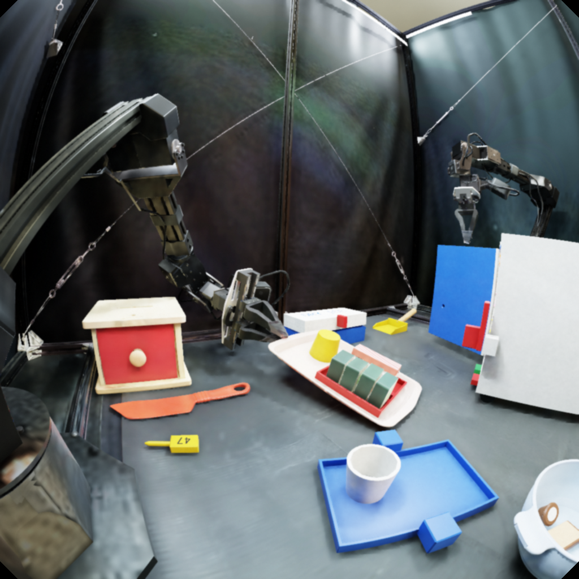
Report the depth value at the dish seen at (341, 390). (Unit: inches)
about 13.2 inches
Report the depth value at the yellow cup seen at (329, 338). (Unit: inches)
about 16.0 inches
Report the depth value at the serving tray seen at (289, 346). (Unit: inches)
about 16.9 inches
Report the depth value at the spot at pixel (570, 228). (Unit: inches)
about 19.1 inches
